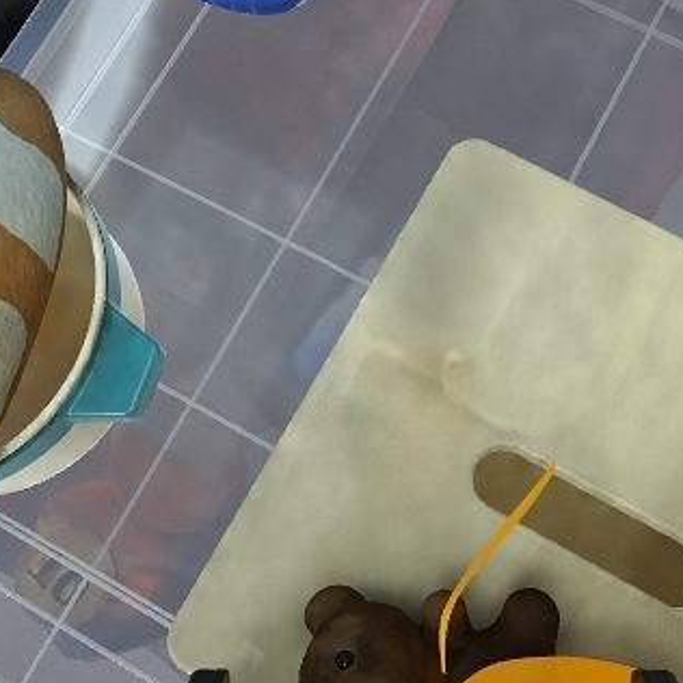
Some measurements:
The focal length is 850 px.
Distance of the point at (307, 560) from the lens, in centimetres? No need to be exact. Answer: I'd estimate 20 centimetres.
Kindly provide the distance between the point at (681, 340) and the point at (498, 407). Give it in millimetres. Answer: The distance is about 48 millimetres.
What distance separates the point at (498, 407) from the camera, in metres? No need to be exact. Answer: It's about 0.20 metres away.
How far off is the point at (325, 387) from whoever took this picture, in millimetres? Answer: The depth is 206 millimetres.
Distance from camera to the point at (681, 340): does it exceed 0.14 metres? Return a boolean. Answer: true
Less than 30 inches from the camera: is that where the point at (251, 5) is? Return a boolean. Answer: true
